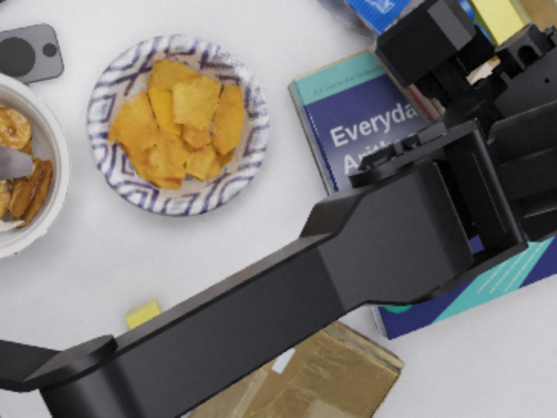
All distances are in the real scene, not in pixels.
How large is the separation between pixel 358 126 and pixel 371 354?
195 mm

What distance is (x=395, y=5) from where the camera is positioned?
69.2 cm

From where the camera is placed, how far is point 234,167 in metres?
0.705

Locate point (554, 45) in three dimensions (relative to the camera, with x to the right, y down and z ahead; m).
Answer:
(0.167, -0.099, 0.498)

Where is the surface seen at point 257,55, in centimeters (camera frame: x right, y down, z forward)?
(-1.8, -13.5, 72.3)

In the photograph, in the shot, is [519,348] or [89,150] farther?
[519,348]

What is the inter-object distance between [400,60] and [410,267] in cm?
20.0

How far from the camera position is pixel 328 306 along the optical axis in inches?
15.32

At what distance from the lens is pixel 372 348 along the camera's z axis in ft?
2.324

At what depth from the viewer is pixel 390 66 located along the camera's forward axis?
0.565 meters

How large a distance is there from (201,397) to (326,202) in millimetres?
126

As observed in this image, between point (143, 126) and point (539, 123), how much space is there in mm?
367

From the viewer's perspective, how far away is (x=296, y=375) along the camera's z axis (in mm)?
678

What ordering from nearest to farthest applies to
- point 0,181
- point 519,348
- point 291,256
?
1. point 291,256
2. point 0,181
3. point 519,348

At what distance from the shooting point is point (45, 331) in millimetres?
723

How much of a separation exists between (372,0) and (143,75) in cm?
20.4

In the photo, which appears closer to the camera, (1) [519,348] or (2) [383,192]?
(2) [383,192]

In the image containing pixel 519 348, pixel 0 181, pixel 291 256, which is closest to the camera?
pixel 291 256

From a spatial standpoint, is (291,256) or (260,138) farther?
(260,138)

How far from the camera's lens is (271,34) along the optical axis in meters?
0.723

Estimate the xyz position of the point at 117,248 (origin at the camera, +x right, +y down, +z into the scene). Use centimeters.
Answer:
(-14.3, 3.5, 72.4)

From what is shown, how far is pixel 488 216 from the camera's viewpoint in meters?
0.436

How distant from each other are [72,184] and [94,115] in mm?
73
